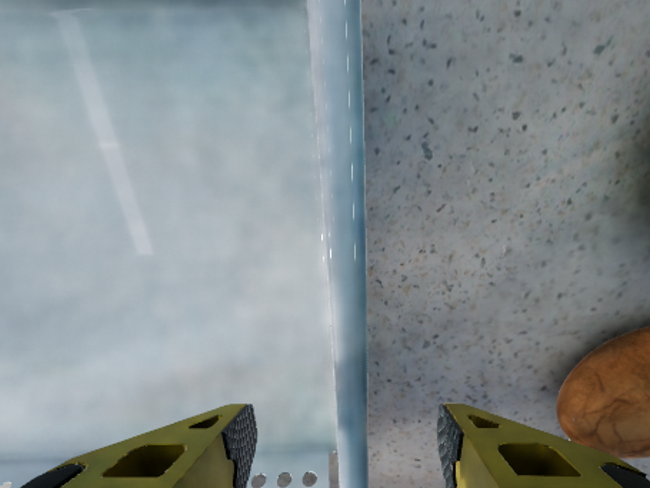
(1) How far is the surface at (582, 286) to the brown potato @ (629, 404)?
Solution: Best guess: 5.8 centimeters.
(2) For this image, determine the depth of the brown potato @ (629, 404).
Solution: The brown potato @ (629, 404) sits about 13.2 centimeters away.
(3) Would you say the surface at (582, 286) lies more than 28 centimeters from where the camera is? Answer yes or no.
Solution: no
